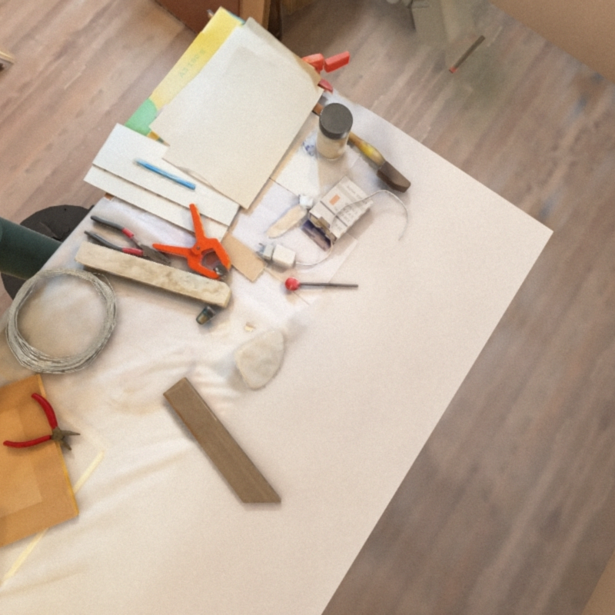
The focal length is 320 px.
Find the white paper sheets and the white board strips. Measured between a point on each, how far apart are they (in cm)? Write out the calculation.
White paper sheets: at (229, 158), depth ≈ 66.7 cm
White board strips: at (145, 150), depth ≈ 66.4 cm
Offset across the image ≈ 17.6 cm
Depth offset = 66.7 - 66.4 = 0.3 cm
Distance = √(offset across the image² + depth offset²) = √(17.6² + 0.3²) = 17.6 cm
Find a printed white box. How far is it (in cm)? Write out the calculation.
Pixel: (317, 235)
Edge pixels: (311, 238), (357, 186)
Apparent size = √((357 - 311)² + (238 - 186)²) = 69 px
True size ≈ 14.2 cm
Depth = focal length · true size / apparent size = 320 · 14.2 / 69 = 65.9 cm
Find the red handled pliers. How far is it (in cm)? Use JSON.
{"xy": [58, 432], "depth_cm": 57.8}
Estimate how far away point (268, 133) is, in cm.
67.2
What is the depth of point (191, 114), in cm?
67.8
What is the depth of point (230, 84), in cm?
68.2
